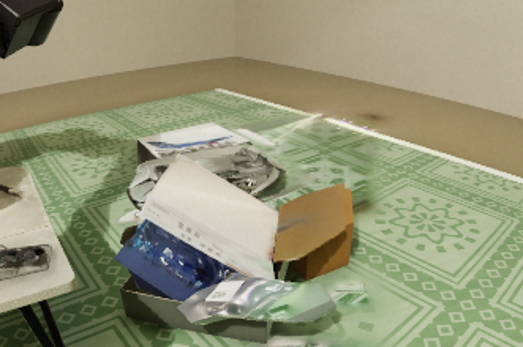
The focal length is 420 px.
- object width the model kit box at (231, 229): 21.3 centimeters
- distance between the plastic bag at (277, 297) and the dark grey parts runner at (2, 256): 36.3 centimeters
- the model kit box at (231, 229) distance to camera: 64.9 centimeters
